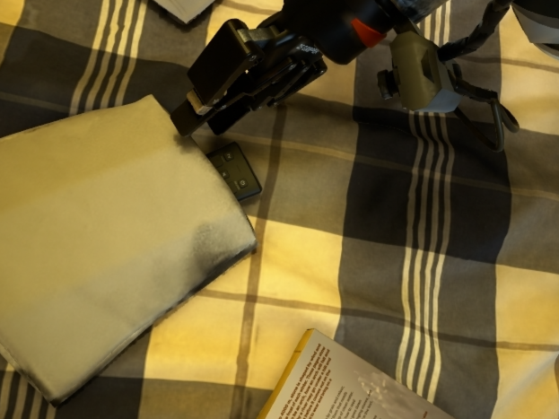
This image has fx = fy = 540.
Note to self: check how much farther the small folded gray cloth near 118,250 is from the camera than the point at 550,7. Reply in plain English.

Around 189 mm deeper.

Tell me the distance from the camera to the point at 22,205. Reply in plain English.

Somewhere near 397 mm.

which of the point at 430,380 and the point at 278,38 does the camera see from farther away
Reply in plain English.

The point at 430,380 is deeper.

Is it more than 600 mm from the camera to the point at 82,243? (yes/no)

no

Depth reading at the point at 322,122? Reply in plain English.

Its depth is about 511 mm.

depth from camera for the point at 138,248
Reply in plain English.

That's 414 mm.

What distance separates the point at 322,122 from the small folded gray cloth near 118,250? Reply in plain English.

223 mm

